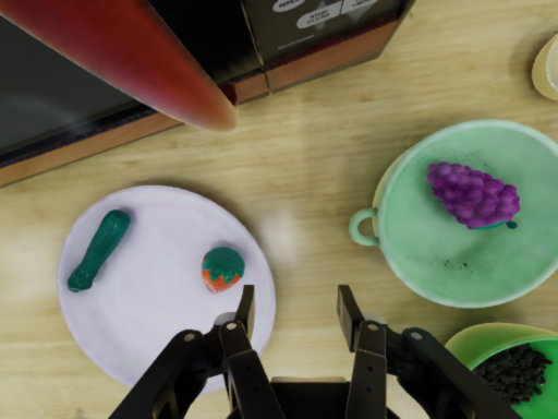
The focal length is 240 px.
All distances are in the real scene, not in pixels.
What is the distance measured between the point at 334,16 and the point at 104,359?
40.2cm

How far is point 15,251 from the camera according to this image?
0.967 ft

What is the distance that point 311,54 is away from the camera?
0.541ft

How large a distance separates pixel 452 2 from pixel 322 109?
148 millimetres

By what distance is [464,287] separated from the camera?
22.8cm

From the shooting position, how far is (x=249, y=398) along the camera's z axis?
0.266 feet

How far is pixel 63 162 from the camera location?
8.87 inches

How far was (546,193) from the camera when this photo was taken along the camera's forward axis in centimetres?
20.9

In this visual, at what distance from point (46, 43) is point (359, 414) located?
0.416ft

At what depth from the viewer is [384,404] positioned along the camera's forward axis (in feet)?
0.260

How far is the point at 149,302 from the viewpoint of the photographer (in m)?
0.289

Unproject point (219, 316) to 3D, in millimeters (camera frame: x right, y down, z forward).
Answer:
(-33, 60, 134)

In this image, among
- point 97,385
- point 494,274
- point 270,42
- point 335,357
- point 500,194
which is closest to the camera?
point 270,42

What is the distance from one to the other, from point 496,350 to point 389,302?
0.092m

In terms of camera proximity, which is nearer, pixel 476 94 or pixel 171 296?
pixel 476 94

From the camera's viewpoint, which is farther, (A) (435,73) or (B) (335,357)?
(B) (335,357)

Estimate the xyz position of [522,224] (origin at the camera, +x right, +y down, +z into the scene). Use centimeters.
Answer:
(22.9, 1.4, 22.8)
